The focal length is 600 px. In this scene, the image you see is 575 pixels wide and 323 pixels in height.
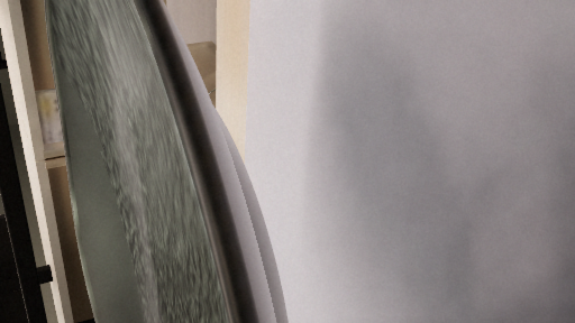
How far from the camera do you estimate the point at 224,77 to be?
419mm

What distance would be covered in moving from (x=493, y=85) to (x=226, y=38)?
25.9cm

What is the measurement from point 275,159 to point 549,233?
6.79 inches

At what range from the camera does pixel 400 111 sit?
211mm

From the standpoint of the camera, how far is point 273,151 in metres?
0.32

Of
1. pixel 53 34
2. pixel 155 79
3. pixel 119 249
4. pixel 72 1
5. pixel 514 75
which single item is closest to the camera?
pixel 155 79

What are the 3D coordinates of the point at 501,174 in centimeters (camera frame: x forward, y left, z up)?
(17.4, -6.2, -0.4)

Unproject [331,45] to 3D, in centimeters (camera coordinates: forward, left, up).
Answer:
(24.3, -1.8, 4.7)

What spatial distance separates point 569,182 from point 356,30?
10.2cm

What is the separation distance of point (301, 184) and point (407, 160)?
89mm

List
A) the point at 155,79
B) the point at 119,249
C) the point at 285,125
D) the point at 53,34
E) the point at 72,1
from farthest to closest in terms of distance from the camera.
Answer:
the point at 285,125, the point at 119,249, the point at 53,34, the point at 72,1, the point at 155,79

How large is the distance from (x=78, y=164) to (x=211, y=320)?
0.389ft

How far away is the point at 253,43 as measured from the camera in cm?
31.2

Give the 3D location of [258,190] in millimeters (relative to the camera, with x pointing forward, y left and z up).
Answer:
(345, 17, -17)

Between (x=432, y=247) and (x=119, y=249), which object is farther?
(x=119, y=249)

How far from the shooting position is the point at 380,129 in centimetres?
22.4

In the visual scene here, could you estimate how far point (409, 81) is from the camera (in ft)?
0.67

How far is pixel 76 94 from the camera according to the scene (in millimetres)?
221

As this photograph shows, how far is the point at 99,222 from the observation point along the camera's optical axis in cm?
24.3

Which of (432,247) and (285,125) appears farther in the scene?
(285,125)

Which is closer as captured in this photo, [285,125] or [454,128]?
[454,128]

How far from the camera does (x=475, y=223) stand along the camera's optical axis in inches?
7.39

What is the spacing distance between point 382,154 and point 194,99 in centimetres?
15.7
